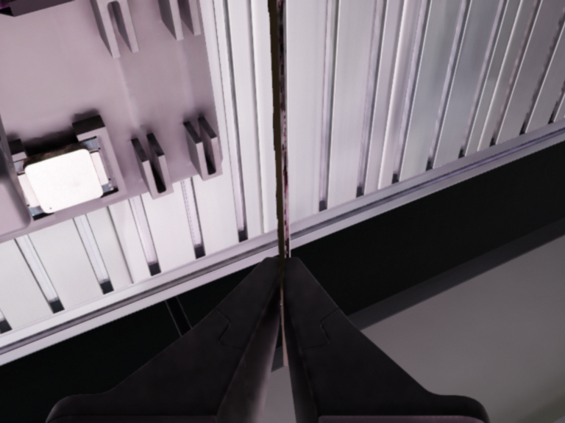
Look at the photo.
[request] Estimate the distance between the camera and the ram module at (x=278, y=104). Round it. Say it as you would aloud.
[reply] Twelve centimetres.
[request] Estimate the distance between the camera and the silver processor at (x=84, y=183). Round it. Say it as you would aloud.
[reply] Thirty-eight centimetres.
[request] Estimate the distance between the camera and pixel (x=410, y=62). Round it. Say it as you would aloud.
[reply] Forty-eight centimetres.
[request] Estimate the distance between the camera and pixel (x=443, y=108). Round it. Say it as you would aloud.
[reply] Fifty-four centimetres.
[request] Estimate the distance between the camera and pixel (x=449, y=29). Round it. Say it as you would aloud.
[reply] Forty-seven centimetres.
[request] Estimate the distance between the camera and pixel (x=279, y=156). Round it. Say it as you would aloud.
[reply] Thirteen centimetres.
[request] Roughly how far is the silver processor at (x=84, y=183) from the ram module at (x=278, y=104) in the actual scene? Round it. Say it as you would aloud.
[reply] Twenty-nine centimetres.
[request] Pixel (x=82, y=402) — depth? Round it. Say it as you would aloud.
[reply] Ten centimetres.
